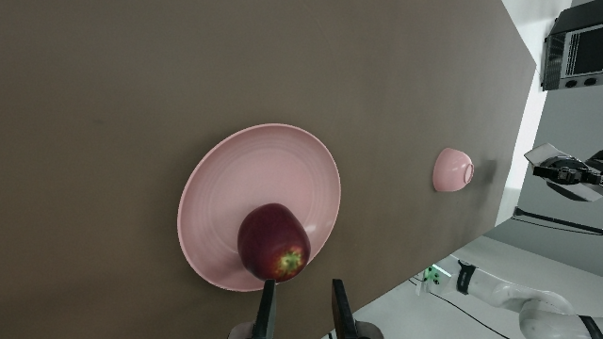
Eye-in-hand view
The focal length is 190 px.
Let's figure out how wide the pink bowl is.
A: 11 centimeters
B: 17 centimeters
A: 11 centimeters
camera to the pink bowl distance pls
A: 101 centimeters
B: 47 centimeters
B: 47 centimeters
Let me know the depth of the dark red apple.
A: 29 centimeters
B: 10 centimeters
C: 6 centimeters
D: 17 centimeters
D: 17 centimeters
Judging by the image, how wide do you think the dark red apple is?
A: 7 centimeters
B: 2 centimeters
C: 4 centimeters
A: 7 centimeters
